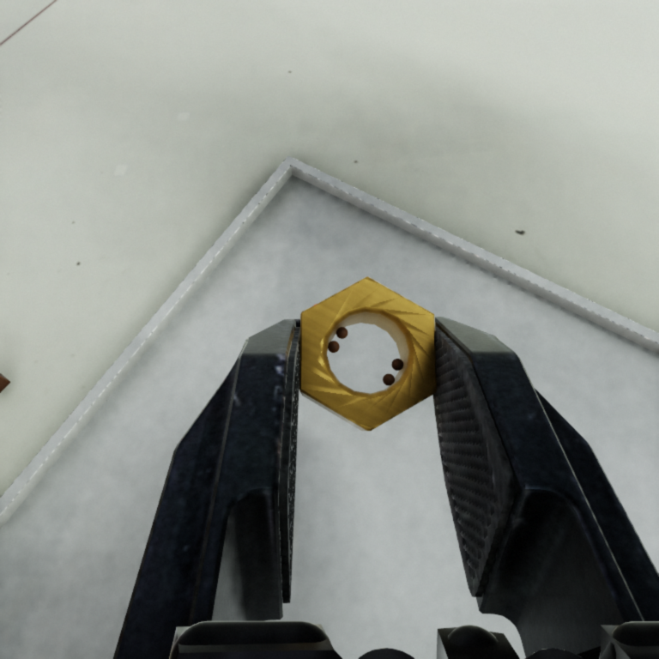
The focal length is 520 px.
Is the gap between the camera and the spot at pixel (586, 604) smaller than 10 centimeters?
yes
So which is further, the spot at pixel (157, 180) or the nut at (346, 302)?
the spot at pixel (157, 180)
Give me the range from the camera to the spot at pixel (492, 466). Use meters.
0.065 meters
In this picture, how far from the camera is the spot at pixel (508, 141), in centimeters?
22.0 centimeters
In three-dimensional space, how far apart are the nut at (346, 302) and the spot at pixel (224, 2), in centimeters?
23.6 centimeters
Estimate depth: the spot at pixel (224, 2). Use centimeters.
26.2 centimeters
